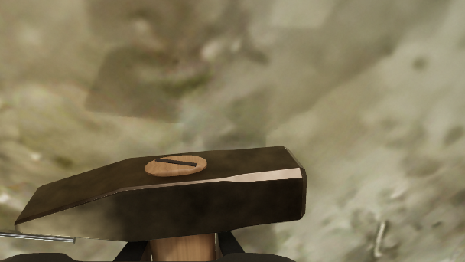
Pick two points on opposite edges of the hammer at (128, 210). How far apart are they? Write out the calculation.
Physical size ≈ 10.4 cm
Edge pixels: (16, 218), (305, 199)
Apparent size = sqrt((305 - 16)^2 + (218 - 199)^2) = 290 px
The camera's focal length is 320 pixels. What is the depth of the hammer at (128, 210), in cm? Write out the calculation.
Depth = focal length * physical size / apparent size = 320 * 10.4 / 290 = 11.5 cm
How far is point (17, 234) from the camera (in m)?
0.18
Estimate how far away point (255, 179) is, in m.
0.12
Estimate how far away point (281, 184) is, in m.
0.12
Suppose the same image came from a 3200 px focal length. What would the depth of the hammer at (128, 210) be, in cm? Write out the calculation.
Depth = focal length * physical size / apparent size = 3200 * 10.4 / 290 = 114.8 cm
